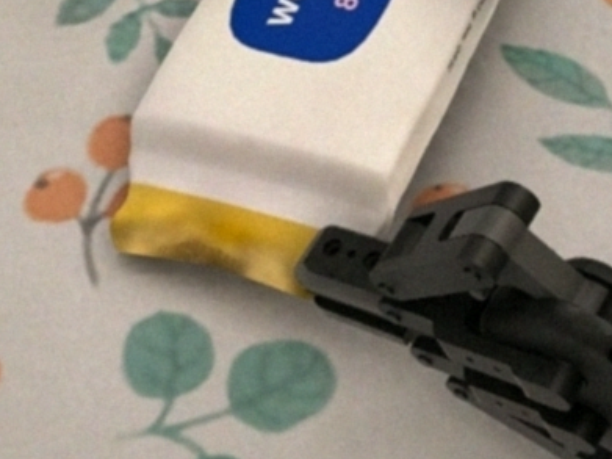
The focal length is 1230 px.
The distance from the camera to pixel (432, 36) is 407mm.
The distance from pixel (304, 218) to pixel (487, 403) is 89mm.
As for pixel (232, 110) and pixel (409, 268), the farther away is pixel (232, 110).
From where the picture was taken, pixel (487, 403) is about 360mm away.
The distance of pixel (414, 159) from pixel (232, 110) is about 63mm.
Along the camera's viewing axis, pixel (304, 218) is 404mm out.
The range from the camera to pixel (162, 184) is 429mm.
